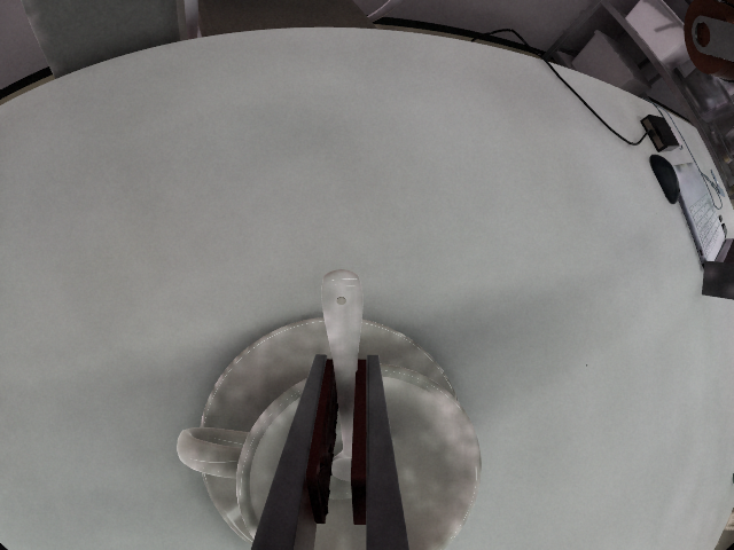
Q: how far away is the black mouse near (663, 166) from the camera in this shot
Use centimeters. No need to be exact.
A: 40 cm
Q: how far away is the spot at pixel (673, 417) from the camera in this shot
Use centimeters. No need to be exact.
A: 28 cm
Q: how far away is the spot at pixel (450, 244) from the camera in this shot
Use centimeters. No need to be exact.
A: 23 cm
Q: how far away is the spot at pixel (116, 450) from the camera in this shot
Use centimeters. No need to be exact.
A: 14 cm
